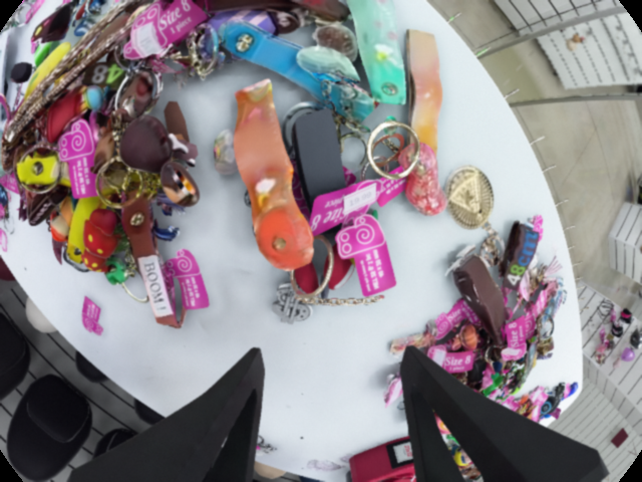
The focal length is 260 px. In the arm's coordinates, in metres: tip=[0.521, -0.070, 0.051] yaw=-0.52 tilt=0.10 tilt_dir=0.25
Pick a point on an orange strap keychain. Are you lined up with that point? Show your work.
Orange strap keychain: at (270, 169)
Spot straight below the gripper: (318, 263)
Gap right in the image ~ -0.026 m
Gap up in the image ~ 0.065 m
Image right, in the arm's axes = (cos(yaw), sin(yaw)) = (cos(-0.52), sin(-0.52)) = (0.868, -0.497)
Image up, in the arm's axes = (-sin(yaw), cos(yaw)) = (0.497, 0.868)
Move = gap right * image right + gap up * image up = -0.026 * (0.868, -0.497) + 0.065 * (0.497, 0.868) = (0.010, 0.069) m
New position = tip + move = (0.521, -0.070) + (0.010, 0.069) = (0.531, -0.001) m
Distance to move = sqrt(0.010**2 + 0.069**2) = 0.070 m
Lined up (within 0.02 m)? 0.070 >= 0.02, so no
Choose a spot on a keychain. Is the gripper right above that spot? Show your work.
Keychain: at (326, 178)
Spot straight below the gripper: (318, 263)
Gap right in the image ~ 0.002 m
Gap up in the image ~ 0.059 m
Image right, in the arm's axes = (cos(yaw), sin(yaw)) = (cos(-0.52), sin(-0.52)) = (0.868, -0.497)
Image up, in the arm's axes = (-sin(yaw), cos(yaw)) = (0.497, 0.868)
Move = gap right * image right + gap up * image up = 0.002 * (0.868, -0.497) + 0.059 * (0.497, 0.868) = (0.031, 0.050) m
New position = tip + move = (0.521, -0.070) + (0.031, 0.050) = (0.552, -0.020) m
Distance to move = sqrt(0.031**2 + 0.050**2) = 0.059 m
Lined up (within 0.02 m)? 0.059 >= 0.02, so no
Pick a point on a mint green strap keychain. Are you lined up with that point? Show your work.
Mint green strap keychain: at (383, 27)
Spot straight below the gripper: (318, 263)
Gap right in the image ~ 0.033 m
Gap up in the image ~ 0.147 m
Image right, in the arm's axes = (cos(yaw), sin(yaw)) = (cos(-0.52), sin(-0.52)) = (0.868, -0.497)
Image up, in the arm's axes = (-sin(yaw), cos(yaw)) = (0.497, 0.868)
Move = gap right * image right + gap up * image up = 0.033 * (0.868, -0.497) + 0.147 * (0.497, 0.868) = (0.102, 0.111) m
New position = tip + move = (0.521, -0.070) + (0.102, 0.111) = (0.623, 0.041) m
Distance to move = sqrt(0.102**2 + 0.111**2) = 0.151 m
Lined up (within 0.02 m)? 0.151 >= 0.02, so no
